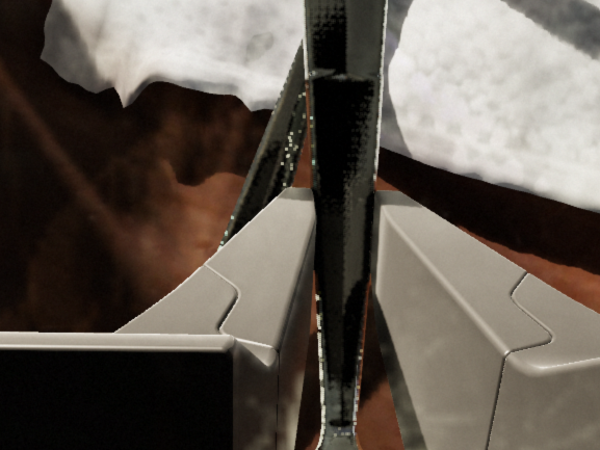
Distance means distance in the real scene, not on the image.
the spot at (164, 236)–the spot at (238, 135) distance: 2.9 centimeters.
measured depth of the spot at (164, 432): 3.8 centimeters.
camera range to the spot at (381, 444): 17.2 centimeters.
